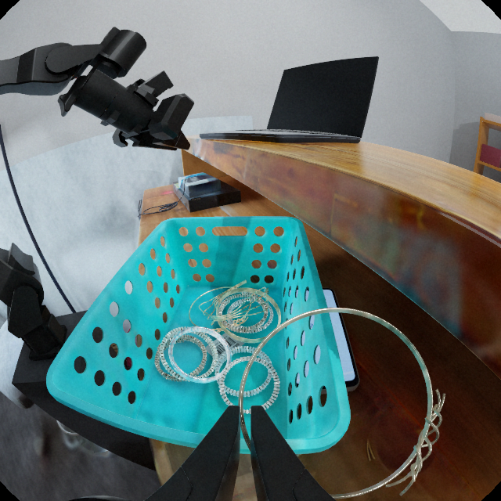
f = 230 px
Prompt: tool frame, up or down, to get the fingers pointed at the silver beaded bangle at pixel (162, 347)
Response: To aim directly at the silver beaded bangle at pixel (162, 347), the end effector must shift, in its own frame, down.

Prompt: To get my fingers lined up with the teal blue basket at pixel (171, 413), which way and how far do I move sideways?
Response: The off-center distance of the teal blue basket at pixel (171, 413) from the gripper centerline is 3.1 inches to the left.

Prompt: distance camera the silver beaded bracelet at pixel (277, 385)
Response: The distance between the lens and the silver beaded bracelet at pixel (277, 385) is 8.3 inches.

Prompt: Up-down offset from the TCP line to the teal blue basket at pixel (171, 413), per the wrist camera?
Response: In the gripper's frame, the teal blue basket at pixel (171, 413) sits relative to its pointing line, up or down, at 4.9 inches down.

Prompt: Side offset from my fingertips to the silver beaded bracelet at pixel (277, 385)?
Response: The lateral move that lines the hand up with the silver beaded bracelet at pixel (277, 385) is 1.2 inches to the right.

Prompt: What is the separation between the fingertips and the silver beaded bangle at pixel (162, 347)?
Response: Distance from the fingertips to the silver beaded bangle at pixel (162, 347): 7.5 inches.

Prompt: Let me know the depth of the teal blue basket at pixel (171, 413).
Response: In this image, the depth of the teal blue basket at pixel (171, 413) is roughly 7.7 inches.

